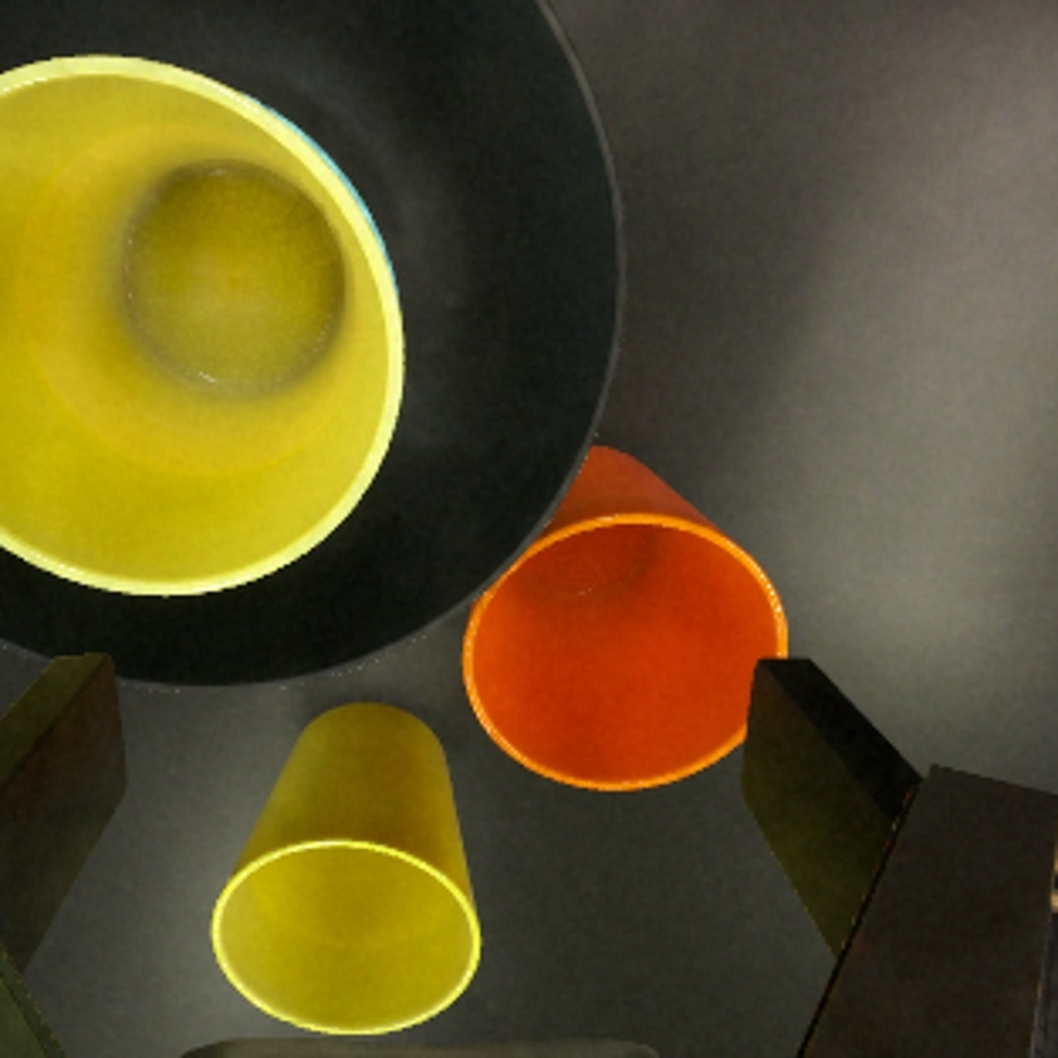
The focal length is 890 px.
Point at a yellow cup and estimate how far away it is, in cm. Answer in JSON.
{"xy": [397, 927], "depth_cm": 29.8}
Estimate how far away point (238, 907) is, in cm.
27.1
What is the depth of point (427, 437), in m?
0.230
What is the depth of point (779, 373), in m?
0.269
